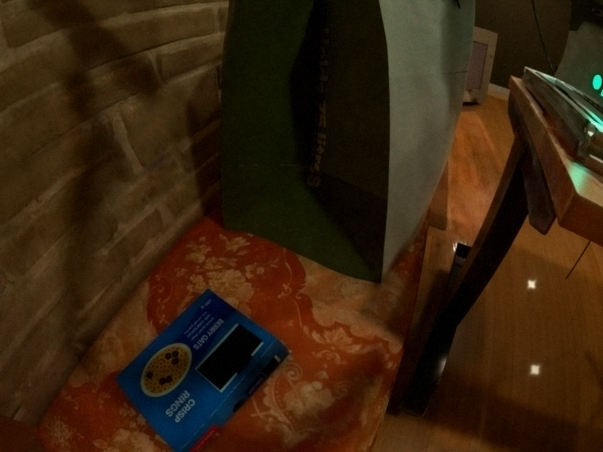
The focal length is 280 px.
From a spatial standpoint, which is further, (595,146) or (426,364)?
(426,364)

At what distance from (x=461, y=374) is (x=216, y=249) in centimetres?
76.3

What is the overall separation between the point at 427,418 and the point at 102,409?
0.743m

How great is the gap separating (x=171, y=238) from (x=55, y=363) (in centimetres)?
32.3

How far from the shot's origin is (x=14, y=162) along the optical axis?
19.3 cm

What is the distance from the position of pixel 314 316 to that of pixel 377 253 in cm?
12.9

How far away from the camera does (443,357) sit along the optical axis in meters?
0.583

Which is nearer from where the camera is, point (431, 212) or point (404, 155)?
point (404, 155)

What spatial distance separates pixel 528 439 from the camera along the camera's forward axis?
17.51 inches

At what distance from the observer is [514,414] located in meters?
0.520

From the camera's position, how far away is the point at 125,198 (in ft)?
1.237

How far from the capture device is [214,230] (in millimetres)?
518

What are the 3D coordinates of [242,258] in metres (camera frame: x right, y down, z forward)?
(-0.100, 0.056, 0.465)

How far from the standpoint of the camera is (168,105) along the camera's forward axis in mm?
401

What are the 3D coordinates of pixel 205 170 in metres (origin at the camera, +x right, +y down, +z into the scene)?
(-0.198, -0.113, 0.543)

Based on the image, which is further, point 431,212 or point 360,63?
point 431,212

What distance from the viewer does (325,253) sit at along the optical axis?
453 mm

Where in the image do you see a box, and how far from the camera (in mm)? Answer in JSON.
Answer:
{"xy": [186, 392], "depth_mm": 271}
